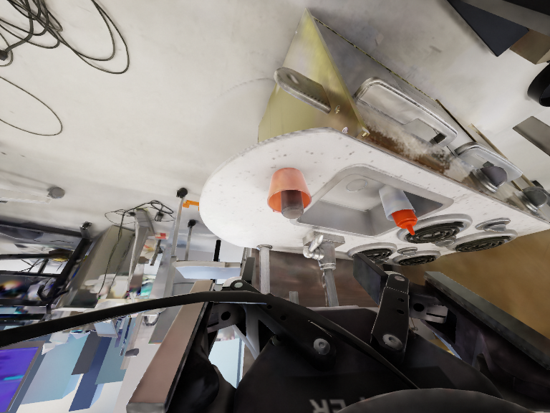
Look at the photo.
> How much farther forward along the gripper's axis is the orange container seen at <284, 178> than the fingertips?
6.7 cm
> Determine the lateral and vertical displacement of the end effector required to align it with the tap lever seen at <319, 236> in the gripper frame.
7.5 cm to the right; 5.3 cm down
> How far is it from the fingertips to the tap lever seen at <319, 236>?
21.2 cm
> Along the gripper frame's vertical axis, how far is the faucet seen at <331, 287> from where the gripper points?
16.0 cm down
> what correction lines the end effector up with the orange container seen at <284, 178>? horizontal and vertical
1.0 cm to the left; 6.8 cm up
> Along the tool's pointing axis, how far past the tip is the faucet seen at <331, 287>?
17.7 cm
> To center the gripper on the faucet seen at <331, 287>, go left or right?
right
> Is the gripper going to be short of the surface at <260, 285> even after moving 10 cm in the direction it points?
yes
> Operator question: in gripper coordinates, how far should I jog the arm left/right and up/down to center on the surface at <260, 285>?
5.0 cm to the left; 18.9 cm down
